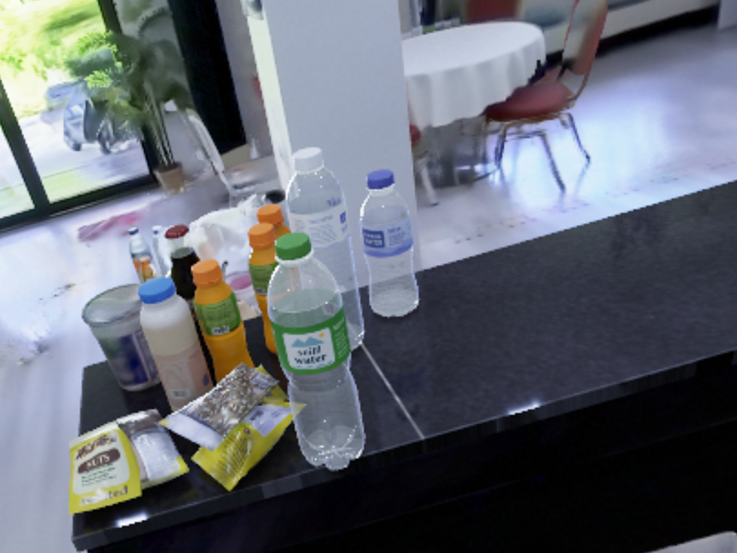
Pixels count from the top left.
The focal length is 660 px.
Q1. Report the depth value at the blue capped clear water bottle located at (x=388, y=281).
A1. Roughly 837 mm

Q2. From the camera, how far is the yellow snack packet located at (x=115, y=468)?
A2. Roughly 614 mm

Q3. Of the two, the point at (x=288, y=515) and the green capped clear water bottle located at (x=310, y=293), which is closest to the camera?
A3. The green capped clear water bottle located at (x=310, y=293)

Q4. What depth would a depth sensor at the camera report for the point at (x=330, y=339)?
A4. Roughly 559 mm

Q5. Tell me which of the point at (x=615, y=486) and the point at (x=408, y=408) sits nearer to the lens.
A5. The point at (x=408, y=408)

